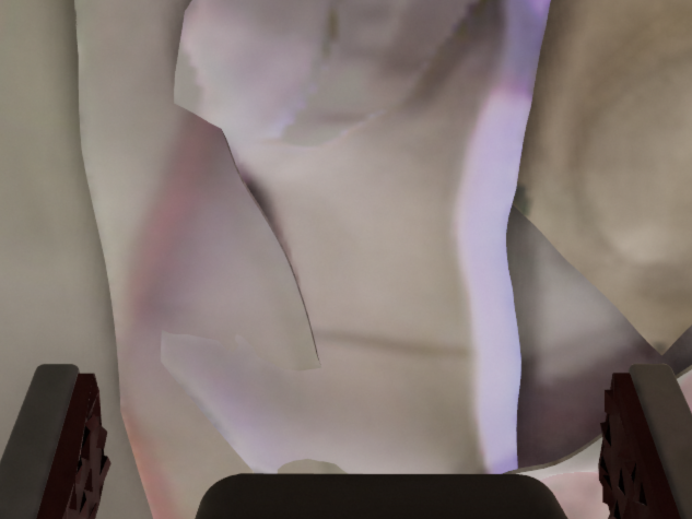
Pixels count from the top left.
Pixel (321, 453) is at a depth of 19.4 cm.
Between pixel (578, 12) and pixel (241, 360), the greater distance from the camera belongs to pixel (241, 360).
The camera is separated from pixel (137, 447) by 20.0 cm.
